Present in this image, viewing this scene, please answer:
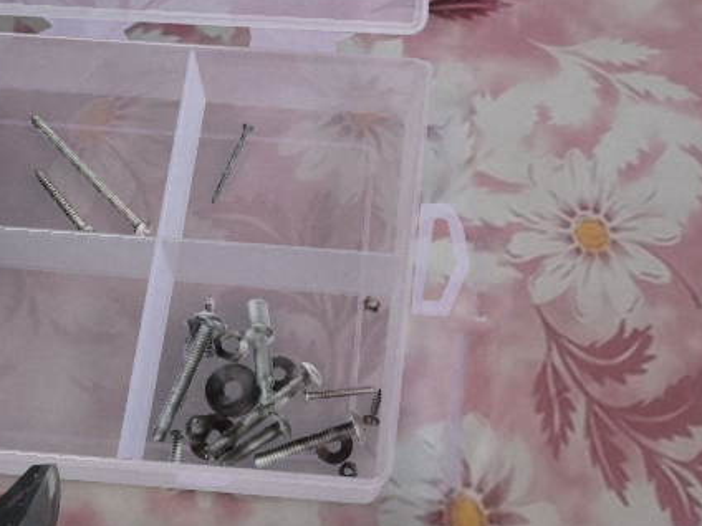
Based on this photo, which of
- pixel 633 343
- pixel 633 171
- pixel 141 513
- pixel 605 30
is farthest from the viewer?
pixel 605 30

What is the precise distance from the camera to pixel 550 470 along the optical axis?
38.5 cm

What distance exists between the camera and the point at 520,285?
1.365 feet

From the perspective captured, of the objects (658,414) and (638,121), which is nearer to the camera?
(658,414)

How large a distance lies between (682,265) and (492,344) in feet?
0.247

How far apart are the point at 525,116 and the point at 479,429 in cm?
12.6

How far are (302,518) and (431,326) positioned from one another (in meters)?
0.079

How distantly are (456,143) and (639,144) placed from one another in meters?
0.068

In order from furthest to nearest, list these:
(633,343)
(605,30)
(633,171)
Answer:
1. (605,30)
2. (633,171)
3. (633,343)

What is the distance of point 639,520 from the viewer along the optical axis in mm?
378

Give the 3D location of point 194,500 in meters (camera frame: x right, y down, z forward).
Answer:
(-0.050, 0.076, 0.381)

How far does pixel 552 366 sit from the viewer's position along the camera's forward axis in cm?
40.2

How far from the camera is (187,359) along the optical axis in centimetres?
39.0

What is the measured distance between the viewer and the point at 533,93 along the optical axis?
0.453m

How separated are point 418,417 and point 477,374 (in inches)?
1.01

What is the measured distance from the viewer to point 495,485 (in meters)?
0.383

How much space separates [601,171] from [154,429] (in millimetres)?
187

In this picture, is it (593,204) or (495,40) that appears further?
(495,40)

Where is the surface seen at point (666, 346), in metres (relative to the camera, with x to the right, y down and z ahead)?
(0.107, 0.028, 0.405)

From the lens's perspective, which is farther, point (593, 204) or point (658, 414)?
point (593, 204)

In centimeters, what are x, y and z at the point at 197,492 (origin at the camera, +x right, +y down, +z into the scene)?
(-4.9, 7.4, 38.3)

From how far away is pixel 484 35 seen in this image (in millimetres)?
466

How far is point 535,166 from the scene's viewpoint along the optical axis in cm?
43.8
